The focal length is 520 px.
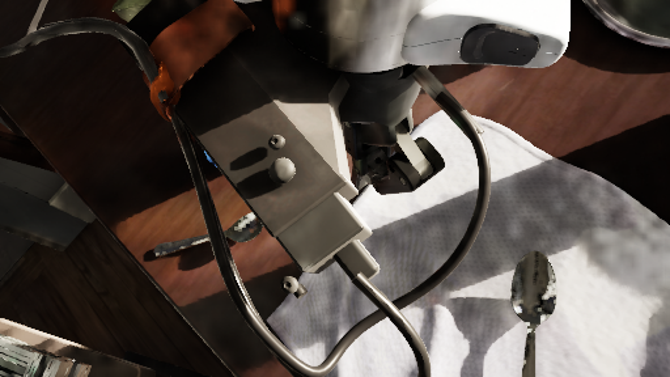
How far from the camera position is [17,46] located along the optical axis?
0.281m

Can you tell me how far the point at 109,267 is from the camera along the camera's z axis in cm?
152.5

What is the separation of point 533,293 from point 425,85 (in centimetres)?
23.0

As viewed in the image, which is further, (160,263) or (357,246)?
(160,263)

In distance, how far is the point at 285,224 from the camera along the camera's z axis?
0.661 ft

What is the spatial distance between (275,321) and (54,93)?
47.3cm

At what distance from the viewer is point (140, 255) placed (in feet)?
1.782

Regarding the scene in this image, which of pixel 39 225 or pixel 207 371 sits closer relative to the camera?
pixel 207 371

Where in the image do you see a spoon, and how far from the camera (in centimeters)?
[543, 295], 39.2 centimeters

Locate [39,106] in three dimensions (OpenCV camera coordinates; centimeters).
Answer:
(-39.8, -11.0, 69.8)

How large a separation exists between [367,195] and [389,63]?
0.863ft

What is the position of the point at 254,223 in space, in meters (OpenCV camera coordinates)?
(-0.078, 0.034, 0.505)

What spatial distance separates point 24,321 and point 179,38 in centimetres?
165.6

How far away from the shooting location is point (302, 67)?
0.226 metres

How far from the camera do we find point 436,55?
217mm

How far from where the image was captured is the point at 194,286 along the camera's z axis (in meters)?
0.507

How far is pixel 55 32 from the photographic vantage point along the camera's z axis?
9.69 inches

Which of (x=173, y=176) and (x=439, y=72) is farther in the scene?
(x=173, y=176)
